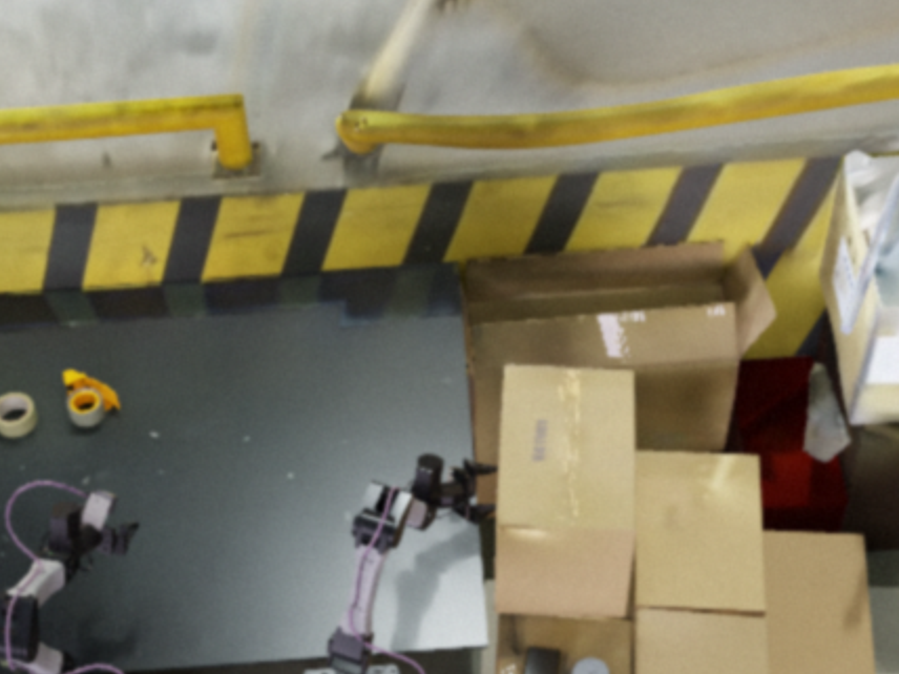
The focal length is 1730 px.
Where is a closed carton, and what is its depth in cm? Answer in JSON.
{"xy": [587, 544], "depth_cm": 363.5}
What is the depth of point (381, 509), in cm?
355.5
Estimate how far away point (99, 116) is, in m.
4.104
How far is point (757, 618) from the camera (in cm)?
381.8
